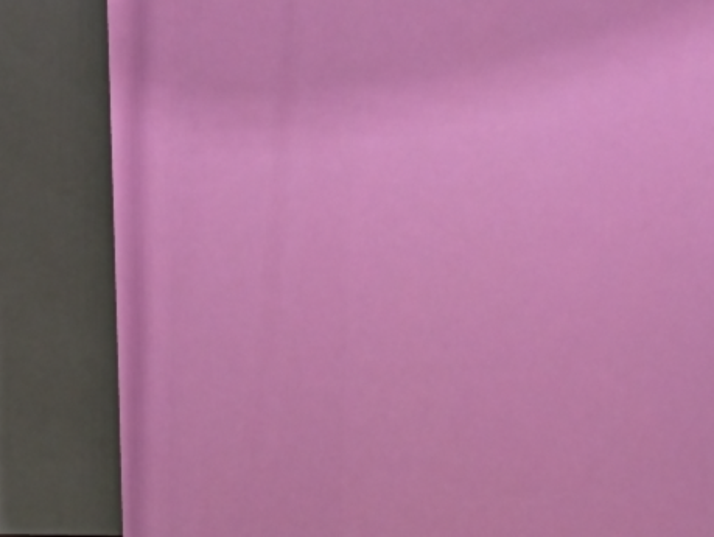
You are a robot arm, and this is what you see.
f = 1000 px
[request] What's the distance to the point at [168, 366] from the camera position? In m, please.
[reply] It's about 0.097 metres away.
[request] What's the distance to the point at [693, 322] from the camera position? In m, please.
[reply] It's about 0.097 metres away.
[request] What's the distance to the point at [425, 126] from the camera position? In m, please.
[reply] It's about 0.096 metres away.
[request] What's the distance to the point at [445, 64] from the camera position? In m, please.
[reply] It's about 0.096 metres away.
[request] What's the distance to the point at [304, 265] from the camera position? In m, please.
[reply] It's about 0.097 metres away.
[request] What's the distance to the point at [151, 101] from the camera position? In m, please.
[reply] It's about 0.096 metres away.
